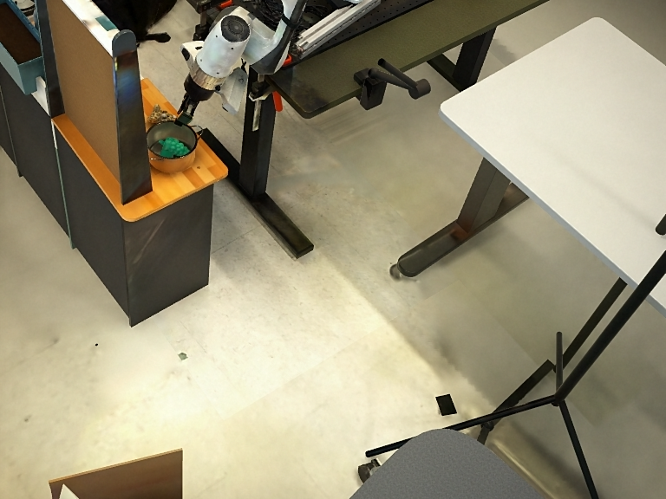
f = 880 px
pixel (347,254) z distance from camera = 9.4 ft
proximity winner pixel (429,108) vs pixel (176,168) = pixel (176,168)
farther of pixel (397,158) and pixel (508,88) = pixel (397,158)
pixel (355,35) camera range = 7.9 ft
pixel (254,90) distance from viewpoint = 7.6 ft
